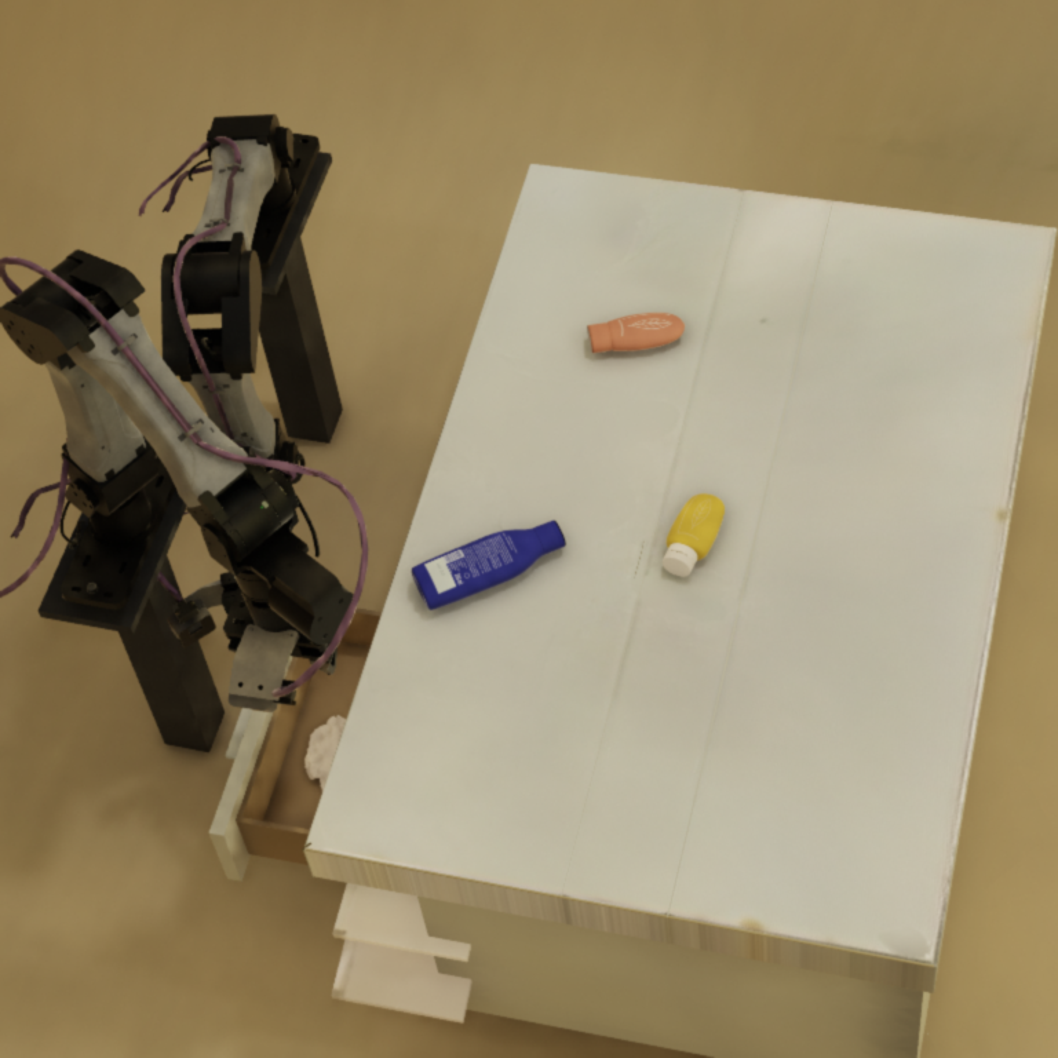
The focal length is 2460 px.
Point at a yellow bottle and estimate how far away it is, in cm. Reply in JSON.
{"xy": [688, 536], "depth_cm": 246.8}
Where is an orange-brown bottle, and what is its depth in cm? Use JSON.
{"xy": [668, 331], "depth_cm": 263.7}
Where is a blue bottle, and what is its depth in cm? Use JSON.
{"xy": [463, 576], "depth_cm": 246.4}
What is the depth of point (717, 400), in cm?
260.3
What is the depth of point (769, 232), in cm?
273.4
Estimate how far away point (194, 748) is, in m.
2.86
